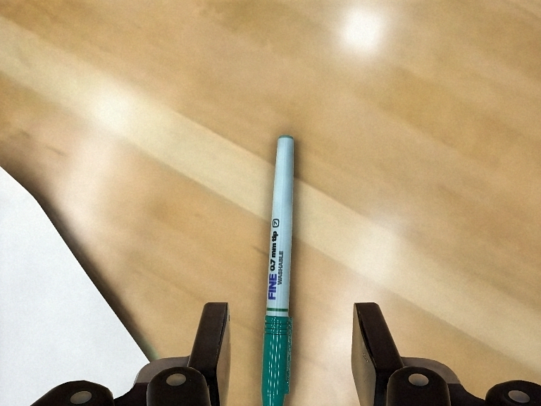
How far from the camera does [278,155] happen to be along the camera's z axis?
0.276m

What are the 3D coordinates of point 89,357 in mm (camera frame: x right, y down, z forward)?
(-86, 73, 263)

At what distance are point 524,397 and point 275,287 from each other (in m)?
0.163

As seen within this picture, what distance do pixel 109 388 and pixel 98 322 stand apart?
0.102 feet

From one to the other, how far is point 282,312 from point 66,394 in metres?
0.160

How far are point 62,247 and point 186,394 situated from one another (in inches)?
7.04

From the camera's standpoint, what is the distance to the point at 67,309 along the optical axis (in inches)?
10.40

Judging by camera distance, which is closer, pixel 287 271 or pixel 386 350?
pixel 386 350

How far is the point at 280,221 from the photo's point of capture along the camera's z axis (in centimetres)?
26.9

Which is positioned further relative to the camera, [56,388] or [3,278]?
[3,278]

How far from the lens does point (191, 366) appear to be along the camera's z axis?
0.125 meters

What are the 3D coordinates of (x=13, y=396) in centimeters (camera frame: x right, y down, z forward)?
(-12.2, 9.2, 26.3)

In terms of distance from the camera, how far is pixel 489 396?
0.362 ft

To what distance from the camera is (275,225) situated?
0.884 ft

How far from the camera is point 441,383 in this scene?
11.3cm

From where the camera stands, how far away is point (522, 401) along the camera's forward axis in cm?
10.8
